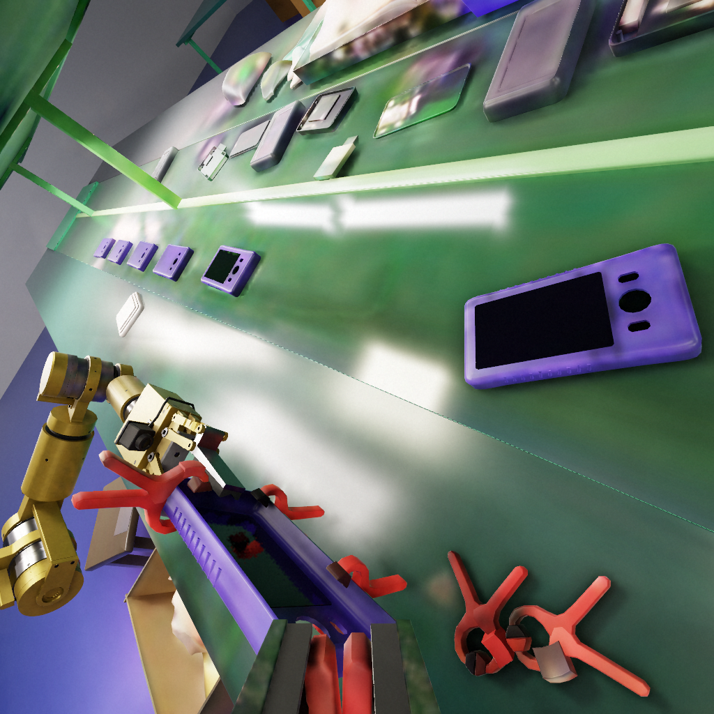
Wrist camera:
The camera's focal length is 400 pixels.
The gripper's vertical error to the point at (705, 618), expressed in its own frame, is 0.080 meters down.
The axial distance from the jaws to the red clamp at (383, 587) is 0.216 meters.
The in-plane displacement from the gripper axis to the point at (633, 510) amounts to 0.223 meters to the right and 0.023 meters down.
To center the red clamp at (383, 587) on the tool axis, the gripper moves 0.027 meters to the right and 0.090 meters down.
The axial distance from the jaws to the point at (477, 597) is 0.245 meters.
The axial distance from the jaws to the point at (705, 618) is 0.157 meters.
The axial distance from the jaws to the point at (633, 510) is 0.202 meters.
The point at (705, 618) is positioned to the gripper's right.
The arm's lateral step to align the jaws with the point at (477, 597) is 0.111 meters to the right.
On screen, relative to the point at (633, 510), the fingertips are lower.
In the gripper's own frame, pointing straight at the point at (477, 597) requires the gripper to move down.
